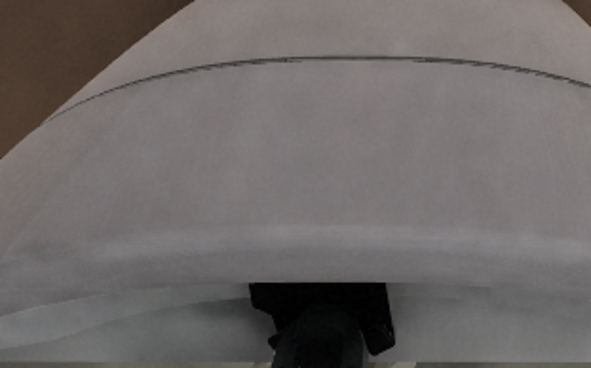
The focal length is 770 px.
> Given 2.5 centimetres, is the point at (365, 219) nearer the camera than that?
No.
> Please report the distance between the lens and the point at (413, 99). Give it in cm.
Somewhere near 8.4 centimetres.
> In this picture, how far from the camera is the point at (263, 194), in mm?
Approximately 67 millimetres.
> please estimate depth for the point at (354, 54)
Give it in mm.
Estimated at 99 millimetres.
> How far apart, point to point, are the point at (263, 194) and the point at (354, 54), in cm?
Around 3.7 centimetres, point to point.
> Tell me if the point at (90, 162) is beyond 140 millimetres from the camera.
No.
